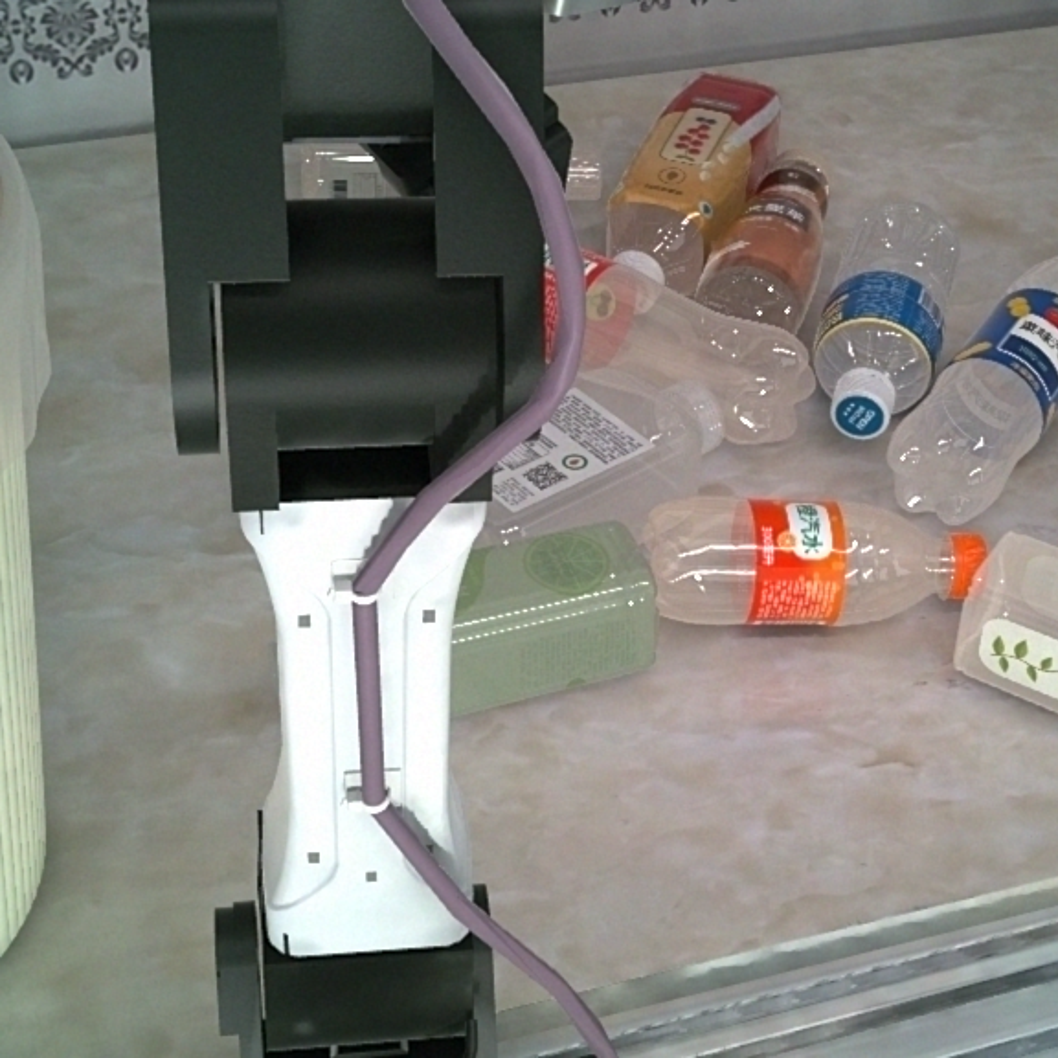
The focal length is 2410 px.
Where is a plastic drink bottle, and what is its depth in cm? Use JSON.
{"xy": [904, 263], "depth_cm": 124.3}
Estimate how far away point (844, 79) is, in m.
1.528
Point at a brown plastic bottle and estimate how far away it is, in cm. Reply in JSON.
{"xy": [752, 256], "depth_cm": 124.0}
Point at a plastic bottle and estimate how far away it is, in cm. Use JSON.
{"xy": [844, 586], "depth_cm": 107.6}
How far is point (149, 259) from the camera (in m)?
1.316
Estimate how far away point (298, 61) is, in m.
0.582
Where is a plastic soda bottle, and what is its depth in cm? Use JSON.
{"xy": [1057, 344], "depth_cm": 121.0}
